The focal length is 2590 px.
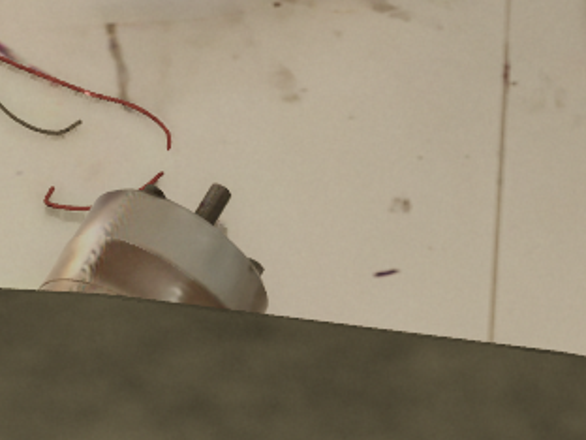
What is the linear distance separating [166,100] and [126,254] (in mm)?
174

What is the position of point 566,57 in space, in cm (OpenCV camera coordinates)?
(14.0, -8.3, 134.0)

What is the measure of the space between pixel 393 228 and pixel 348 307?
0.050 m

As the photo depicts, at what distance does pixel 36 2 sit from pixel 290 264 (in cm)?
20.1

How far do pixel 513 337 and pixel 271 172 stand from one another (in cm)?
14.8

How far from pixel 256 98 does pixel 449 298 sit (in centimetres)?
14.7

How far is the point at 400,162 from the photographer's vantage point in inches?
51.32

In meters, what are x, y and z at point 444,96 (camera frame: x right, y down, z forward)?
(0.077, -0.063, 1.324)

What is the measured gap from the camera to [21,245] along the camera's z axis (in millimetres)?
1269

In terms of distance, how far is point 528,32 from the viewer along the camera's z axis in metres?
1.347

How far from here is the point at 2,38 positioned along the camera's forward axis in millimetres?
1329

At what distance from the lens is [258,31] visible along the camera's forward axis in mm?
1339

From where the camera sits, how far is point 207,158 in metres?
1.299

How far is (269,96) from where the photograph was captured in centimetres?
131.9

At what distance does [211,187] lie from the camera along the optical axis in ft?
4.042

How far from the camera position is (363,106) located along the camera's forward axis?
4.328 ft

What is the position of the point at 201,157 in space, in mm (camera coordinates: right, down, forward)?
(-46, -32, 1299)

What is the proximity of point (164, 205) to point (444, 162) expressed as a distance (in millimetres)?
189
